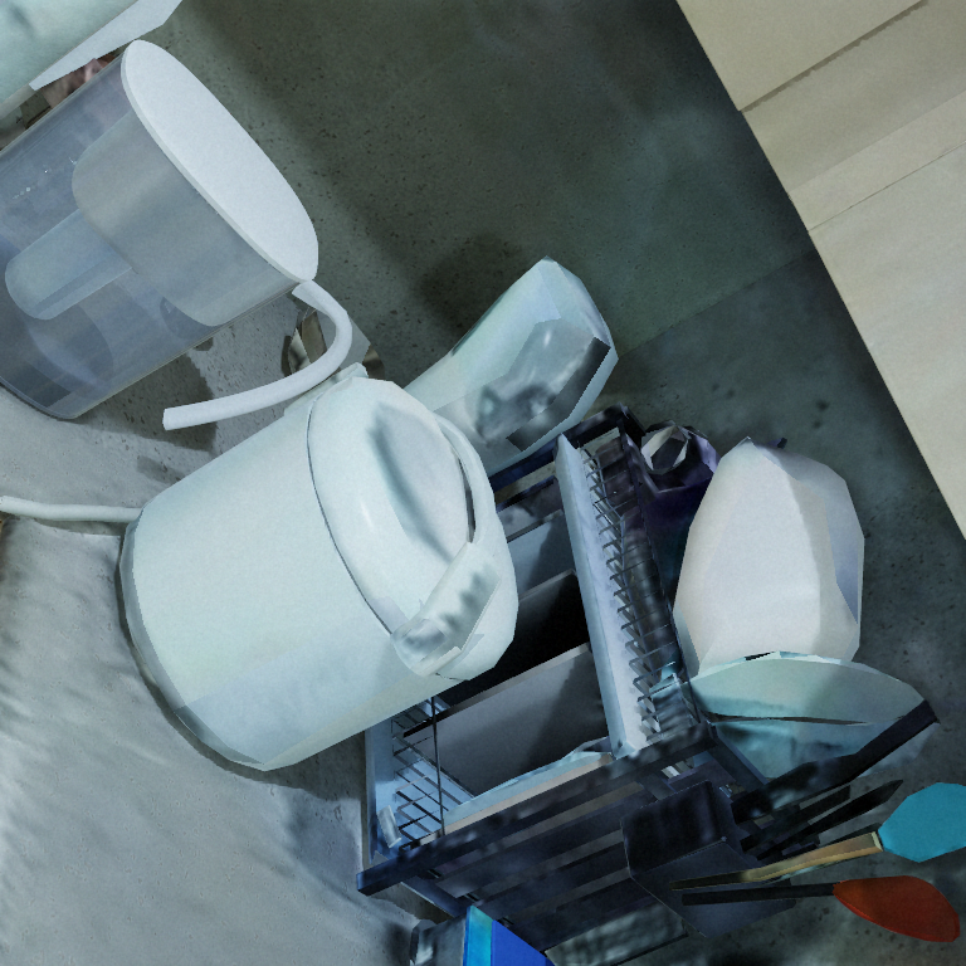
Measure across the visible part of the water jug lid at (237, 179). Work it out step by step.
Actual size: about 20.8 cm
Opposite edges: (124, 51), (316, 268)
Size in the image = sqrt((316 - 124)^2 + (268 - 51)^2) = 290 px
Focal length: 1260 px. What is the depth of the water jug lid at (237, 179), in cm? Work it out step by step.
Depth = focal length * actual size / size in the image = 1260 * 20.8 / 290 = 90.4 cm
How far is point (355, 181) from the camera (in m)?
1.465
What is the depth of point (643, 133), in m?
1.457
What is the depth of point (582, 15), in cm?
135.3
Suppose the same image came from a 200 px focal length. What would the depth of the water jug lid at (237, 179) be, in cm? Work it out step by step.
Depth = focal length * actual size / size in the image = 200 * 20.8 / 290 = 14.3 cm
